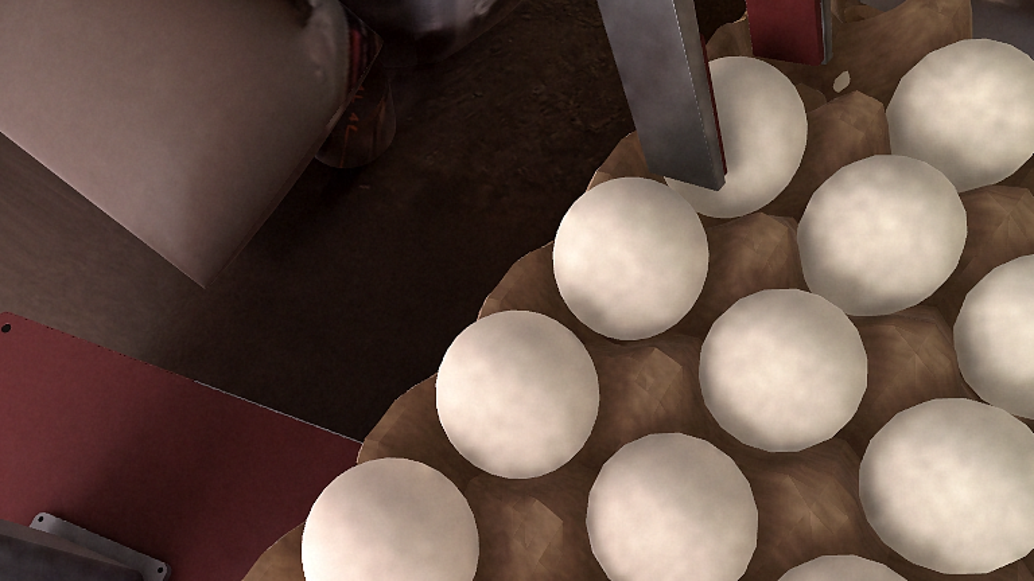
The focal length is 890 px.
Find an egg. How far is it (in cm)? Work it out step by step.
Position in the image: (607, 258)
Edges: (630, 177), (630, 340)
Apparent size = 340 - 177 = 163 px
True size ≈ 4.4 cm
Distance from the camera = focal length × true size / apparent size = 890 × 4.4 / 163 = 24.0 cm
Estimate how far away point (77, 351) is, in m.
1.11
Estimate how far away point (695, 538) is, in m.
0.20
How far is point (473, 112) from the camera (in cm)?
158.2
